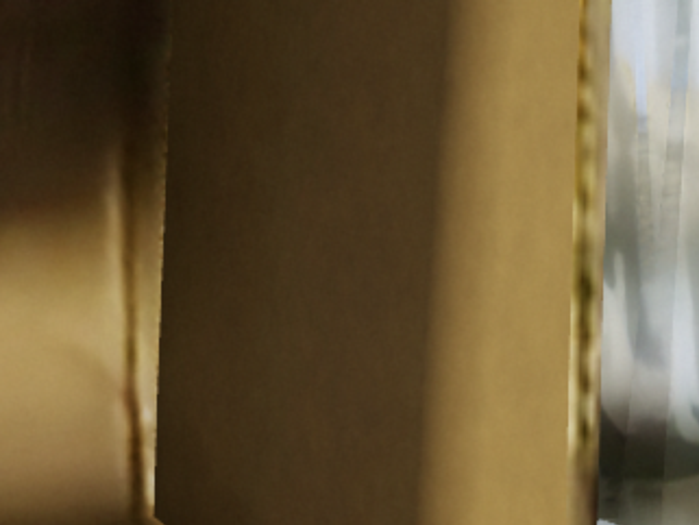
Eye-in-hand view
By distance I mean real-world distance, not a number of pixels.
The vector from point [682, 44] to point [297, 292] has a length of 69cm.
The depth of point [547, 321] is 29cm.
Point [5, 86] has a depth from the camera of 44cm.
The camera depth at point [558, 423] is 29cm.
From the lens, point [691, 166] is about 102cm away.
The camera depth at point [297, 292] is 38cm.
